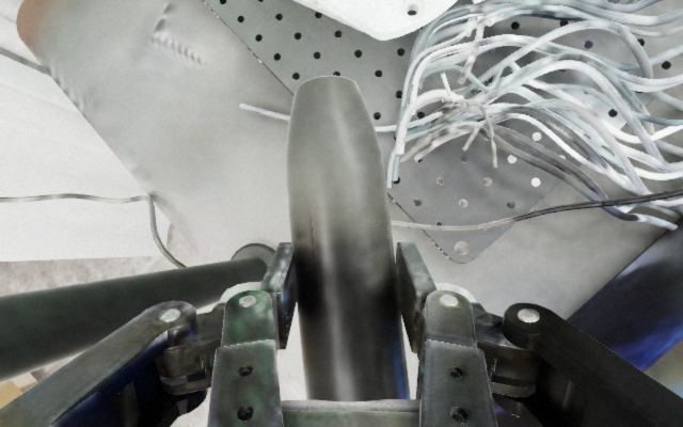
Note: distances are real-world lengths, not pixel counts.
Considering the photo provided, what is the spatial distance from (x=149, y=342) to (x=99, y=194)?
967 mm

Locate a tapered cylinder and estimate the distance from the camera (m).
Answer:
(322, 138), 0.118 m

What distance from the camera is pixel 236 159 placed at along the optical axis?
32.3 cm

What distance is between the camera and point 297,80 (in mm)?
300

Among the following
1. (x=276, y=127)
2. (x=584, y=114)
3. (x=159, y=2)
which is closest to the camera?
(x=584, y=114)

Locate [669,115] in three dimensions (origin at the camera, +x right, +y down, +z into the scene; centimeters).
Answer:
(25.9, -7.7, 27.2)

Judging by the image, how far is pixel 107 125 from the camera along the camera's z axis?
1.128ft

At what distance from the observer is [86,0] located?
1.158ft

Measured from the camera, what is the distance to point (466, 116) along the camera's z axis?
27.3cm

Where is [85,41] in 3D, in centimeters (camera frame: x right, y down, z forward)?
(-26.1, -17.6, 35.1)

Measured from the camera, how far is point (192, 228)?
326mm

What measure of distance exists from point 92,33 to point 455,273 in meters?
0.42

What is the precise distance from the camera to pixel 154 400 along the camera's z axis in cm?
8.8

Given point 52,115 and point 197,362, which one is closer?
point 197,362

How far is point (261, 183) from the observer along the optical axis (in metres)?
0.32

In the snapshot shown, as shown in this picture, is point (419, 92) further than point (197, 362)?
Yes

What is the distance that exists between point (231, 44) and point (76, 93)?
0.17 meters

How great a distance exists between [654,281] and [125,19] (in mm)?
505
